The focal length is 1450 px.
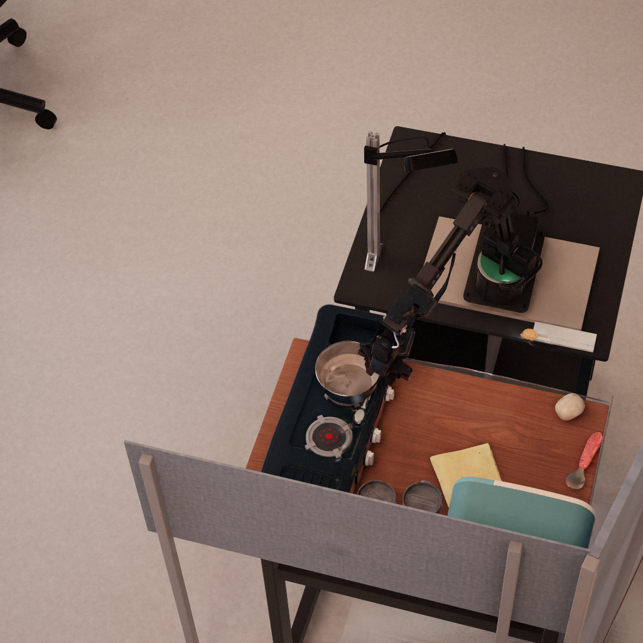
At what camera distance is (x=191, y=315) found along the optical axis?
3.657 meters

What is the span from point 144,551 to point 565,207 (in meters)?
1.215

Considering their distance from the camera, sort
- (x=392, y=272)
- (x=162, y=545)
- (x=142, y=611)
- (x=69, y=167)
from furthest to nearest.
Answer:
(x=69, y=167), (x=142, y=611), (x=392, y=272), (x=162, y=545)

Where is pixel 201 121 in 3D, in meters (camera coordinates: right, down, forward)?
(-0.336, -0.561, 4.064)

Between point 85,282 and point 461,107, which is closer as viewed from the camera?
point 85,282

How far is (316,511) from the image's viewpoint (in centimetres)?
235.4

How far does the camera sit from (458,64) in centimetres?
416.3

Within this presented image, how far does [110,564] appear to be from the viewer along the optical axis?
3246 mm

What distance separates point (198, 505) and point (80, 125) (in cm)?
189.0

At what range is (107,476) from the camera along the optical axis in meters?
3.383

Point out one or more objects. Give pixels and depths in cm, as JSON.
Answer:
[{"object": "red handled utensil", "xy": [575, 483], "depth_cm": 250.5}]

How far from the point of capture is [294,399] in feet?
8.456

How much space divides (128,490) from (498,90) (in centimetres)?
159.2

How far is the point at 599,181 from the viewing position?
9.607 ft

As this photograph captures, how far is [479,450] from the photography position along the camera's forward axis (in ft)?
8.338

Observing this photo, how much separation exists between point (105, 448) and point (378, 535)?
1231 millimetres

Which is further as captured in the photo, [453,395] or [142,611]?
[142,611]

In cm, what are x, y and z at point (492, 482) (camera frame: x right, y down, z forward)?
(27.6, 26.0, 234.0)
